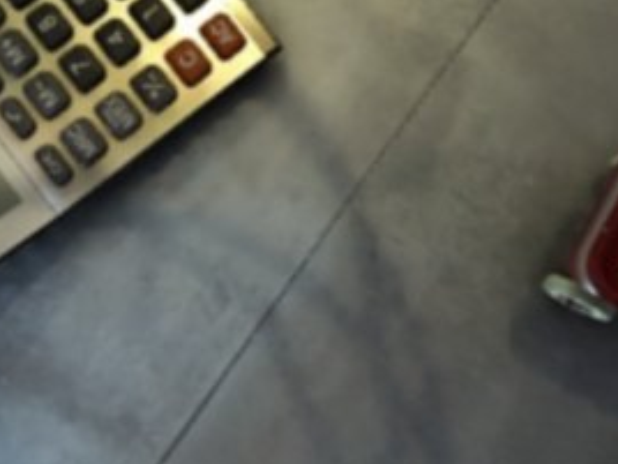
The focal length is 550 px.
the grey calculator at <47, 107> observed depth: 0.162 m
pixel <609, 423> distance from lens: 0.204 m
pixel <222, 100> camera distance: 0.185 m
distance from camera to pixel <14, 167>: 0.162 m
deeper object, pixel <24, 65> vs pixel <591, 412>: pixel <591, 412>
